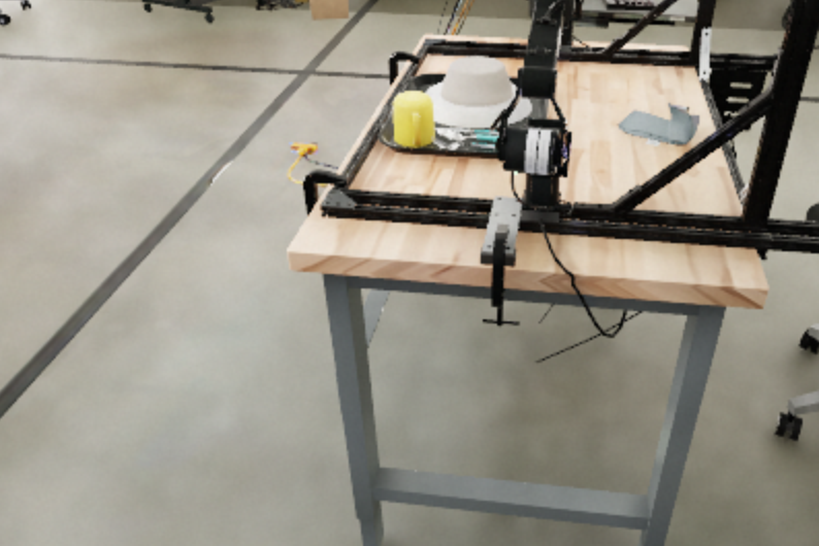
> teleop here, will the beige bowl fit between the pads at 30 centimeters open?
yes
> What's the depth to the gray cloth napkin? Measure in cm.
Looks like 153 centimeters.
